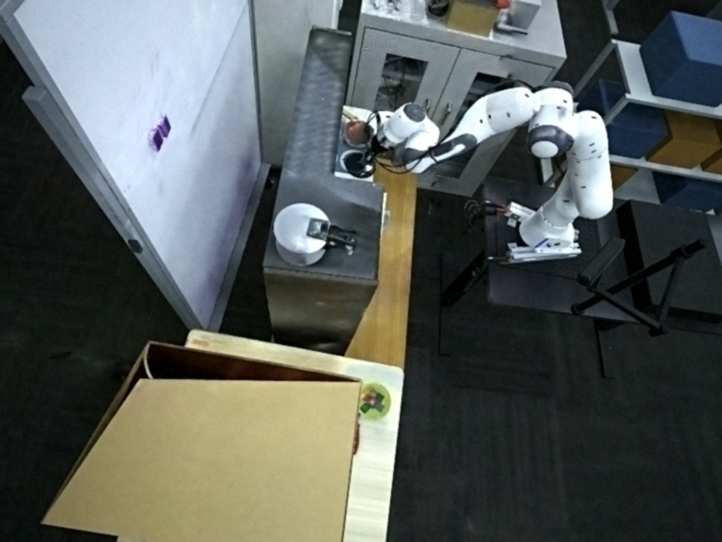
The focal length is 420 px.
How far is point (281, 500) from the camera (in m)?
1.008
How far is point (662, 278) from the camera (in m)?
1.630
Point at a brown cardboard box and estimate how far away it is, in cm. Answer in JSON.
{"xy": [275, 436], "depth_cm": 106.4}
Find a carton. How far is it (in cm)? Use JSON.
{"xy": [485, 15], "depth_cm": 170.3}
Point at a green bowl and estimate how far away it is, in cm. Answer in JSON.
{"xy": [383, 390], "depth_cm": 144.9}
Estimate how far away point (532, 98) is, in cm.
113.0
